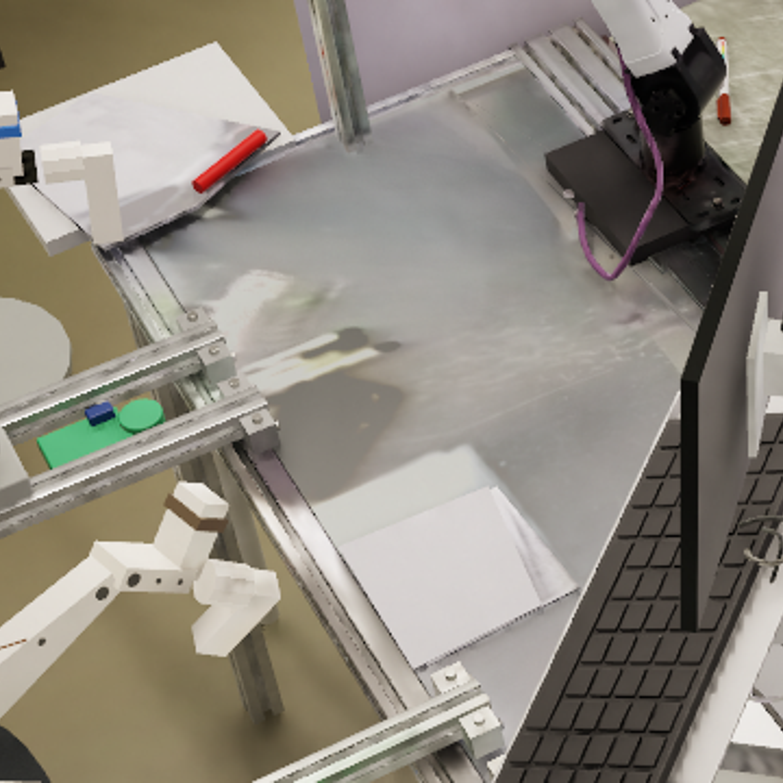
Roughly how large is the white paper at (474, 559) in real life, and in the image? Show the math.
Physical size ~ 15.7 cm
Endpoints: (376, 610), (532, 530)
Size in pixels = sqrt((532 - 376)**2 + (610 - 530)**2) = 175 px
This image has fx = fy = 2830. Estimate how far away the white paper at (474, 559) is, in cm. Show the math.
Distance from the camera = focal length * physical size / size in pixels = 2830 * 15.7 / 175 = 253.9 cm
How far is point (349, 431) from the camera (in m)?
2.63
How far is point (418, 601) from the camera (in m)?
2.47
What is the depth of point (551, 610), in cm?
244.7
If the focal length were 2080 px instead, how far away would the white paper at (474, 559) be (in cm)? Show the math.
Distance from the camera = focal length * physical size / size in pixels = 2080 * 15.7 / 175 = 186.6 cm
